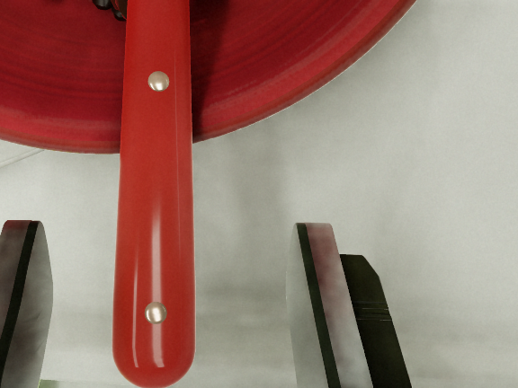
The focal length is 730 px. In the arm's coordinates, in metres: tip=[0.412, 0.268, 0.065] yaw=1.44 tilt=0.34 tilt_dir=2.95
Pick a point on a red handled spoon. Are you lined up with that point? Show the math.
Red handled spoon: pixel (159, 111)
Where the gripper would land: (169, 227)
Offset right in the image ~ -0.002 m
Offset up in the image ~ 0.021 m
Image right, in the arm's axes = (cos(yaw), sin(yaw)) = (cos(1.44), sin(1.44)) = (0.130, 0.991)
Image up, in the arm's axes = (-sin(yaw), cos(yaw)) = (-0.991, 0.130)
Move = offset right * image right + offset up * image up = -0.002 * (0.130, 0.991) + 0.021 * (-0.991, 0.130) = (-0.021, 0.001) m
Target = tip + move = (0.412, 0.268) + (-0.021, 0.001) = (0.391, 0.269) m
Length of the move = sqrt((-0.021)**2 + 0.001**2) = 0.021 m
Lined up (within 0.02 m)? 0.021 >= 0.02, so no
